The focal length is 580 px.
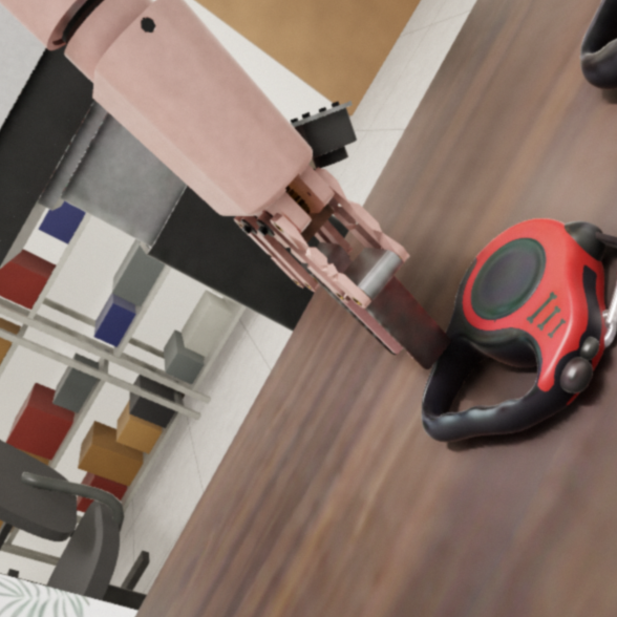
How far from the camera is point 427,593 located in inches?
11.24

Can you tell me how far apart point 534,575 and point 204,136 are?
0.22m

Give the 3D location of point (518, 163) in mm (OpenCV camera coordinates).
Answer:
(142, -98, 388)

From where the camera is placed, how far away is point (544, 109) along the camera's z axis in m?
0.39

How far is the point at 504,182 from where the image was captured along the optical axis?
0.39m

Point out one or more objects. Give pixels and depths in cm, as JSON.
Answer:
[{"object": "red retractable leash housing", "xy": [555, 320], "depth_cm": 25.9}]

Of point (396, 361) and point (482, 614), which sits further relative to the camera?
point (396, 361)

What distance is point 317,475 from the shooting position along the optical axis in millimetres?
418

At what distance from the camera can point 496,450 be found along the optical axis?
0.951 ft

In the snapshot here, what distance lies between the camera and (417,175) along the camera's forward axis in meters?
0.51

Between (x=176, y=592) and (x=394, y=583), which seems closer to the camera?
(x=394, y=583)

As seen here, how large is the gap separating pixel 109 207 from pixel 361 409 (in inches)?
13.35

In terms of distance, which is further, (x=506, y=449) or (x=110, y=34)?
(x=506, y=449)

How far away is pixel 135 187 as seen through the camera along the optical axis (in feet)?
1.92

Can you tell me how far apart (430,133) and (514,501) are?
0.36 meters

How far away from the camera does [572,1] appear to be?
425mm

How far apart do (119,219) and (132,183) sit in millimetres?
39

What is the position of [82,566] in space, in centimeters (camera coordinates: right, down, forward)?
(-68.4, 78.0, 177.7)
